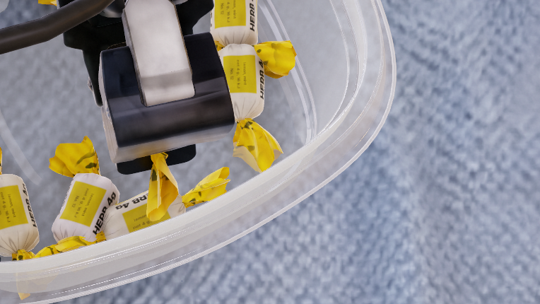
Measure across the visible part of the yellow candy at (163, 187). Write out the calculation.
Physical size ≈ 1.7 cm
Edge pixels: (161, 217), (166, 154)
Size in pixels = √((166 - 161)² + (217 - 154)²) = 63 px
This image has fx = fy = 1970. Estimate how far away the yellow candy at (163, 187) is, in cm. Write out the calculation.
Depth = focal length · physical size / size in pixels = 1970 · 1.7 / 63 = 53.2 cm
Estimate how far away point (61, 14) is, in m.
0.34
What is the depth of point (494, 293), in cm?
62.0
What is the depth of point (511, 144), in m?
0.64
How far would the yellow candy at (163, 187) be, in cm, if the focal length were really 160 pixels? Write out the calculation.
Depth = focal length · physical size / size in pixels = 160 · 1.7 / 63 = 4.3 cm
